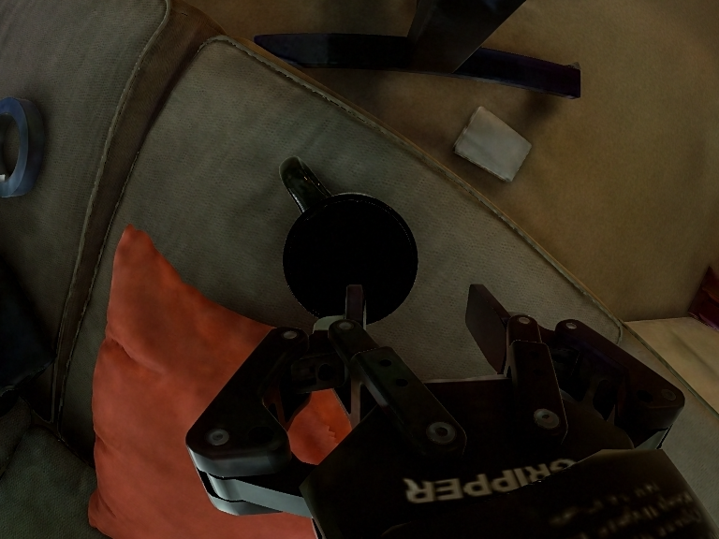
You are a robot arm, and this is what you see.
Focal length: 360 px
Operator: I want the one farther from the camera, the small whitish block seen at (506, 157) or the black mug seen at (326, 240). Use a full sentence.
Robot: Of the small whitish block seen at (506, 157) and the black mug seen at (326, 240), the more distant from the viewpoint is the small whitish block.
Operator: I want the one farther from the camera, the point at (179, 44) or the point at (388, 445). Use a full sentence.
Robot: Of the point at (179, 44) and the point at (388, 445), the more distant from the viewpoint is the point at (179, 44).
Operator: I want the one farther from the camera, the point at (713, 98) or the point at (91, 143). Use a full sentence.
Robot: Of the point at (713, 98) and the point at (91, 143), the more distant from the viewpoint is the point at (713, 98).
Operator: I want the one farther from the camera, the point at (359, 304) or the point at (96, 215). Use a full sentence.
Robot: Of the point at (359, 304) and the point at (96, 215), the more distant from the viewpoint is the point at (96, 215).
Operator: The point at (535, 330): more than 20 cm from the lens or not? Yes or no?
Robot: No
